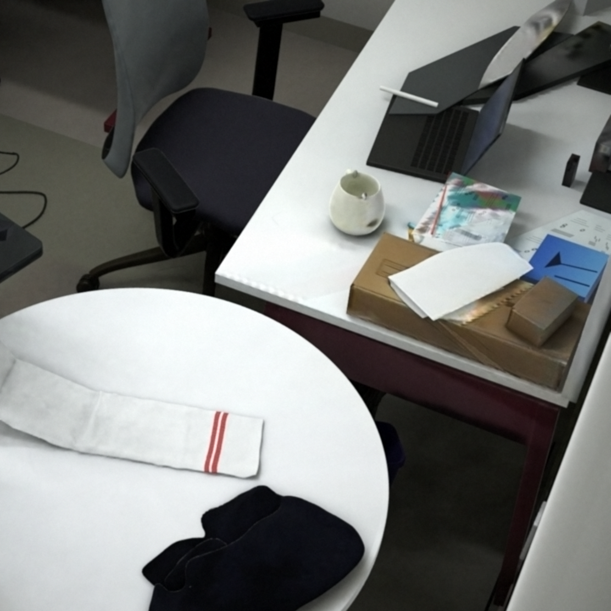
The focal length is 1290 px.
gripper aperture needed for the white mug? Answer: 12cm
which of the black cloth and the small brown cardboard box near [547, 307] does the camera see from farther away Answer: The small brown cardboard box
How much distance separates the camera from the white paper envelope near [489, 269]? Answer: 258cm
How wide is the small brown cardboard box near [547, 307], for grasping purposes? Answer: 9cm
